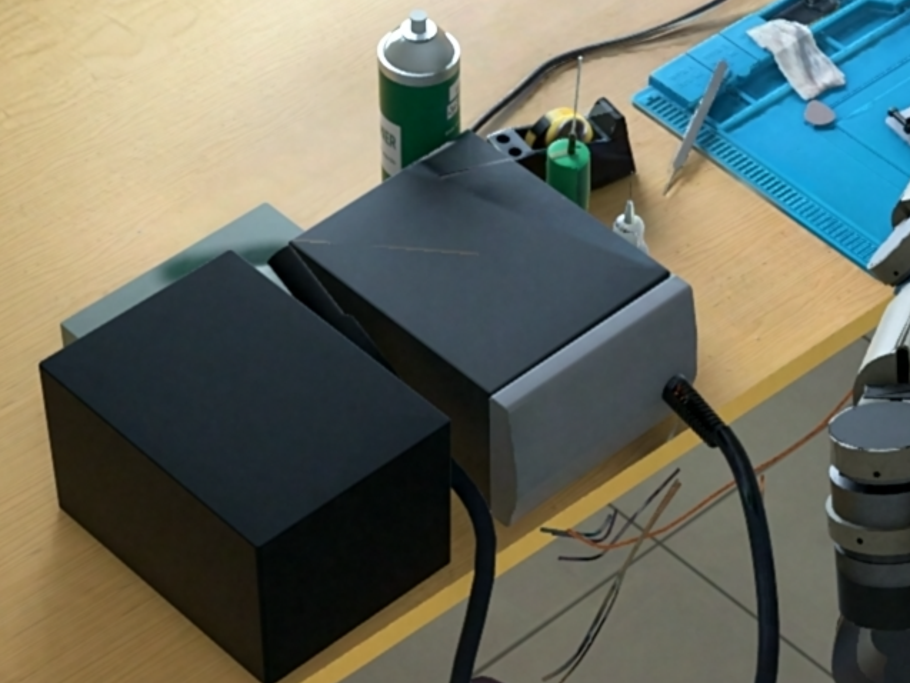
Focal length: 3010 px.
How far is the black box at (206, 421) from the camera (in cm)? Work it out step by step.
Real span ≈ 29.1 cm
Endpoints: (98, 327), (404, 594)
Apparent span = √((404 − 98)² + (594 − 327)²) = 406 px
Distance from the camera = focal length × real span / apparent span = 3010 × 29.1 / 406 = 215.7 cm
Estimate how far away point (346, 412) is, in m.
2.114
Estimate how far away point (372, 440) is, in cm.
209.7
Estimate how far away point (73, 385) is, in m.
2.122
